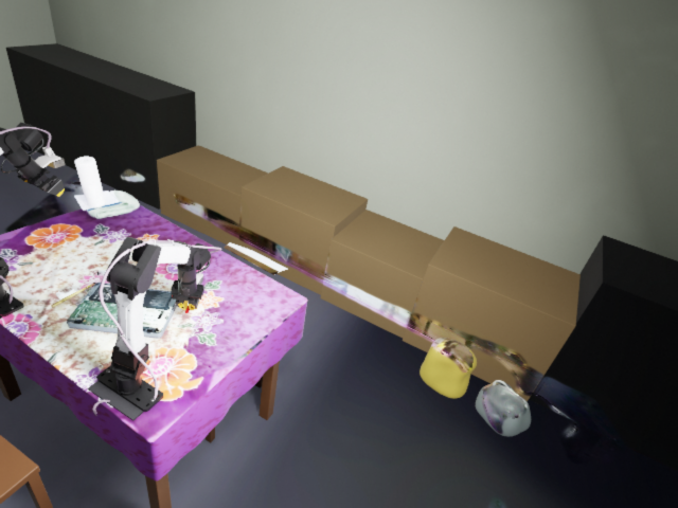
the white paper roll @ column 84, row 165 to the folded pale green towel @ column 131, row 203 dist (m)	0.27
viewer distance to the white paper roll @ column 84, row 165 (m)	1.81
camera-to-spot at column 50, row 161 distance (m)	1.46
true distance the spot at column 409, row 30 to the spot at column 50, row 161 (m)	1.91
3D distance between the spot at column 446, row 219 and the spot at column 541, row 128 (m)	0.77
